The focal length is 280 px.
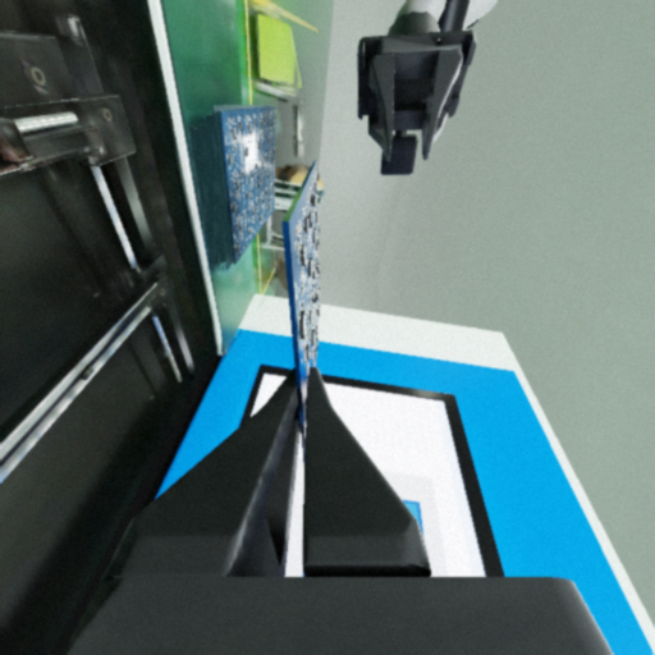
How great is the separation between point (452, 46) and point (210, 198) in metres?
0.252

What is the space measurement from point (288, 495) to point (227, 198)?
0.874ft

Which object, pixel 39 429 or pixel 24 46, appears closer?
pixel 24 46

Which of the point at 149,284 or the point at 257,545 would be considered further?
the point at 149,284

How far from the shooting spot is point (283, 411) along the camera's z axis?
0.081 m

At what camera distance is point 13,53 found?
15.3 centimetres

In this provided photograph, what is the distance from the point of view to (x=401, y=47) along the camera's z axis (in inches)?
9.55

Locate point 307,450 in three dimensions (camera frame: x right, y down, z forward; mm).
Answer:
(-5, 28, 64)

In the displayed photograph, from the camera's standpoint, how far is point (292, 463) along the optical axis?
98mm

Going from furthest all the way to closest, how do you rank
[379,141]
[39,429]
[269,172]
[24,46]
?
[269,172]
[379,141]
[39,429]
[24,46]

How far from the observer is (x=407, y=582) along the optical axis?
39 millimetres

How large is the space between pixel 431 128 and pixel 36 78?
0.268m

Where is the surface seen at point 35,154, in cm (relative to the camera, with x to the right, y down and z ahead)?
(-17.3, -10.3, 16.5)

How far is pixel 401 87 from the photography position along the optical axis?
0.282 metres

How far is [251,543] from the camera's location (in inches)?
2.02

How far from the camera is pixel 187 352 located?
44.1 cm

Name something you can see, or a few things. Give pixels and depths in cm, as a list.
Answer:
- blue circuit board panel (308, 268): 13.0 cm

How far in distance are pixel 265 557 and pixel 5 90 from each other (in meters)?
0.257
